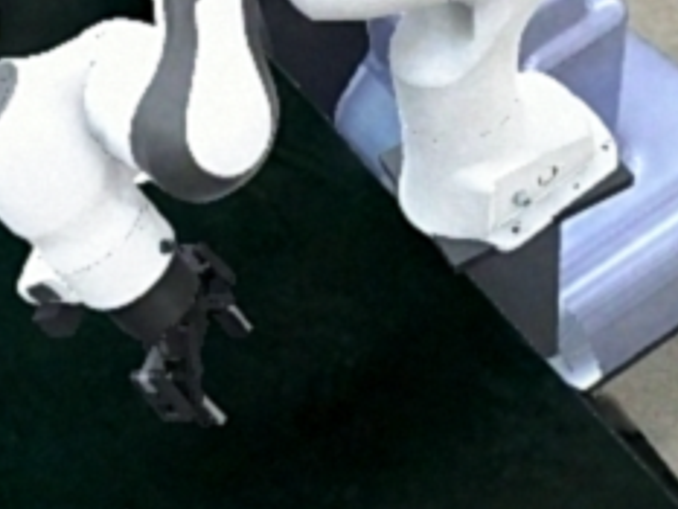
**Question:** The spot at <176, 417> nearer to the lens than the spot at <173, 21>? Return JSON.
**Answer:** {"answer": false}

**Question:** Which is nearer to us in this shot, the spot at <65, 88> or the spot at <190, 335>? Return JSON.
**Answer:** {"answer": "spot at <65, 88>"}

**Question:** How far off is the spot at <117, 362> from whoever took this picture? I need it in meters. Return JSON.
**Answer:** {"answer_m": 1.02}

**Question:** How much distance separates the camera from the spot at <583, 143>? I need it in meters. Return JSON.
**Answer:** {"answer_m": 0.99}

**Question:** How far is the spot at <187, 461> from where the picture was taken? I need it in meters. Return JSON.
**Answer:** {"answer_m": 0.94}

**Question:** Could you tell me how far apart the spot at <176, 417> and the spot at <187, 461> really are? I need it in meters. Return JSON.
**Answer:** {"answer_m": 0.19}

